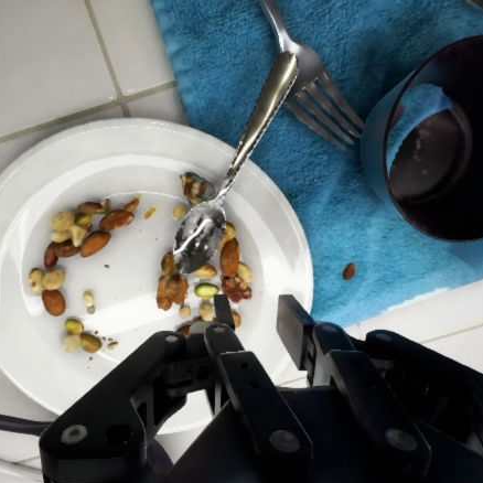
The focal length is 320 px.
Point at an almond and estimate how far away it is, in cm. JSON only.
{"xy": [96, 242], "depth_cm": 19.8}
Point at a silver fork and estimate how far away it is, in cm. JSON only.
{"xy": [311, 68], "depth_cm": 18.3}
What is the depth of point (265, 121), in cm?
16.9
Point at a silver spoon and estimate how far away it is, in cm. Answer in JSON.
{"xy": [204, 219], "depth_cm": 19.7}
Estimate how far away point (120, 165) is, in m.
0.185
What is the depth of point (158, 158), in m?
0.183
